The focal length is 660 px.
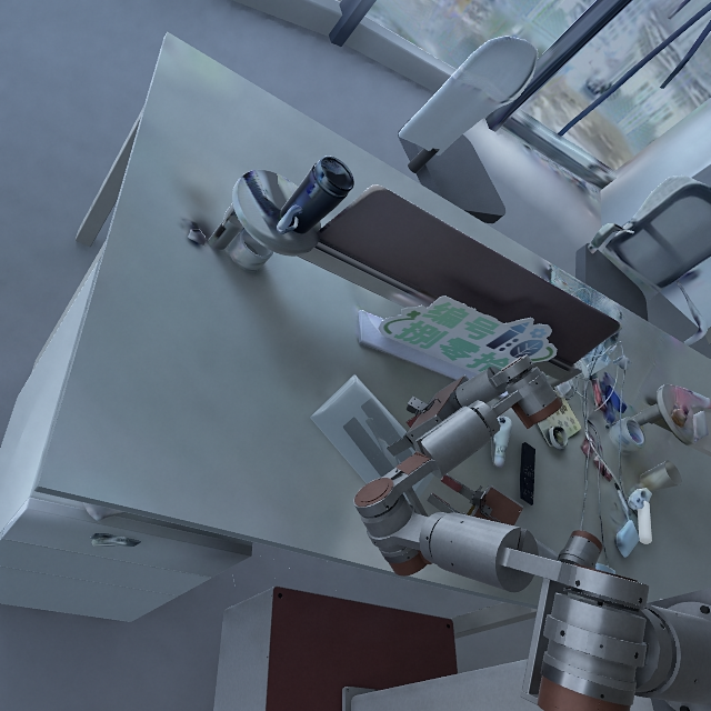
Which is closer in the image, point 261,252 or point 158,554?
point 158,554

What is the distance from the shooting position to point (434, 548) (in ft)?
3.025

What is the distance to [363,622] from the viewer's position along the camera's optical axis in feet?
5.454

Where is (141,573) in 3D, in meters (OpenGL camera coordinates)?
(-0.415, -0.423, -1.283)

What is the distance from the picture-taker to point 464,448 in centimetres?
105.7

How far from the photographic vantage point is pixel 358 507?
102.9cm

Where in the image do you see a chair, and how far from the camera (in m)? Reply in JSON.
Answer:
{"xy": [431, 160], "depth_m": 2.687}

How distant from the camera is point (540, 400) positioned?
1.096m

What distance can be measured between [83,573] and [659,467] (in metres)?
1.556

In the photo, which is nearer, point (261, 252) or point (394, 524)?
point (394, 524)

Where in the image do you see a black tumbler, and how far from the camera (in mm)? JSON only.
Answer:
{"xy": [319, 204], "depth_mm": 1239}

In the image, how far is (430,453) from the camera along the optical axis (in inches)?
41.03

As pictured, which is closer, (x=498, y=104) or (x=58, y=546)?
(x=58, y=546)

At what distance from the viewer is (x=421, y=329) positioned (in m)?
1.527

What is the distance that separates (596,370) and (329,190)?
118.0 centimetres

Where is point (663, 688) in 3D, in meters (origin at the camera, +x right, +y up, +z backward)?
(0.344, -0.372, -0.739)

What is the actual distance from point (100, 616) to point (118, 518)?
1.995 feet

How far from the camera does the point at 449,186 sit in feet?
8.773

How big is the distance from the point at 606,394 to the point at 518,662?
1.061 meters
